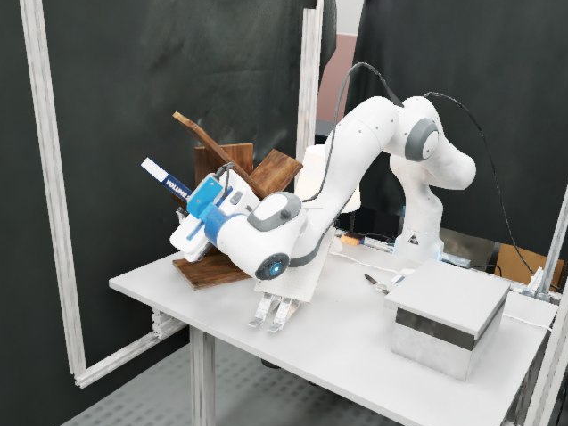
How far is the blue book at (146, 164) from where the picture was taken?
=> 1.22 meters
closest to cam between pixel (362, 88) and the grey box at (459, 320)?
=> the grey box at (459, 320)
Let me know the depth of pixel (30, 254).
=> 1.26 meters
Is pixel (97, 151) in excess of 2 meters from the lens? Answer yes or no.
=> no
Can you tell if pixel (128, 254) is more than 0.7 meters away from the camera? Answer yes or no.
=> yes
